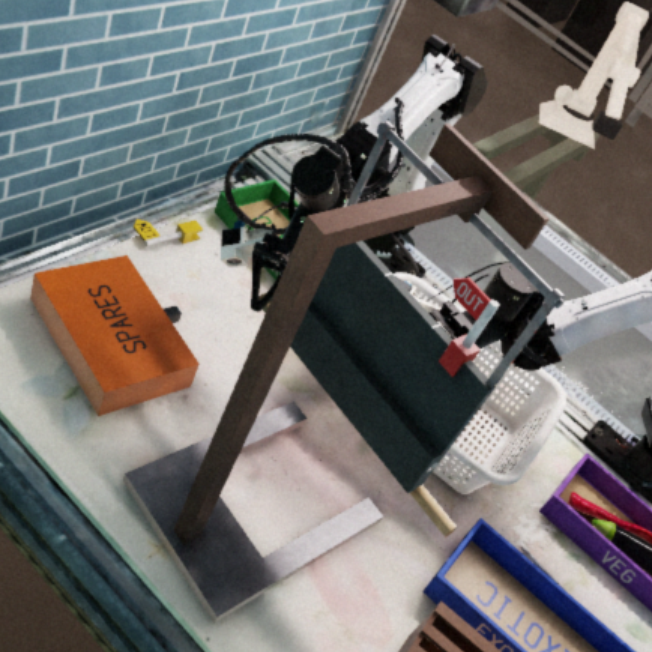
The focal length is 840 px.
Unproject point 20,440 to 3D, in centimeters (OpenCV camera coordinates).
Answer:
(-38.6, 14.5, 109.5)

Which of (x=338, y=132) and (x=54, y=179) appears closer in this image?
(x=54, y=179)

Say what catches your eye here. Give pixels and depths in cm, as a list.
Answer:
- orange box [107, 325]: 117.1 cm
- white plastic basket [523, 418]: 135.1 cm
- stand [392, 364]: 97.9 cm
- purple container [588, 484]: 133.6 cm
- red sign [463, 350]: 88.4 cm

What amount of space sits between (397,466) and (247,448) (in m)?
0.254

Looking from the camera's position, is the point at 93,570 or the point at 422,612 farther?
the point at 422,612

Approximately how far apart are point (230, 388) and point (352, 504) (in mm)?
244

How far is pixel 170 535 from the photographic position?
103.2cm

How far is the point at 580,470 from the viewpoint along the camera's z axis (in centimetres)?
134.3

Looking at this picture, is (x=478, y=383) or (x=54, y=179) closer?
(x=478, y=383)

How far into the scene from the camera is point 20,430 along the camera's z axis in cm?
108.1

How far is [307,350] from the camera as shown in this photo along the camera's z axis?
107.2 cm

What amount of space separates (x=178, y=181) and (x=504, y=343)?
0.682 meters

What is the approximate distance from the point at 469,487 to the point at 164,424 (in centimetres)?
44.4

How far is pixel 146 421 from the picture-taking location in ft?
3.776

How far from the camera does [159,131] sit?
1.369m

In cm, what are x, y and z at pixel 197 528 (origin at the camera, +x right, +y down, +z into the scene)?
(-15.1, 23.9, 101.4)

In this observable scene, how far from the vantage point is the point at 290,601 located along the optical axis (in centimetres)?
104.4

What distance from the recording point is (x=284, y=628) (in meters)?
1.018
